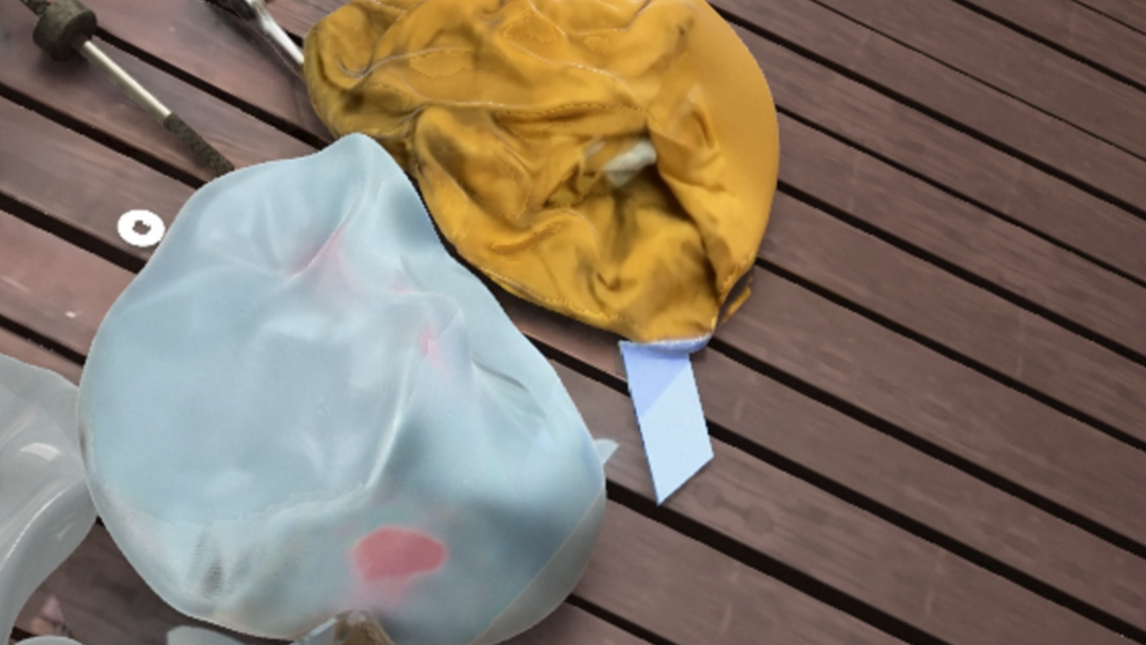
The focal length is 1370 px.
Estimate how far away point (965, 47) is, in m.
1.030
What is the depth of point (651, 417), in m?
0.762
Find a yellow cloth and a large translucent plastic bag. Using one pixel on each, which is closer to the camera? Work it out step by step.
Yellow cloth: pixel (525, 121), depth ≈ 78.2 cm
Large translucent plastic bag: pixel (310, 301), depth ≈ 53.1 cm
Compare the depths: 53.1 < 78.2
Answer: large translucent plastic bag
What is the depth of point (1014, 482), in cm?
80.9
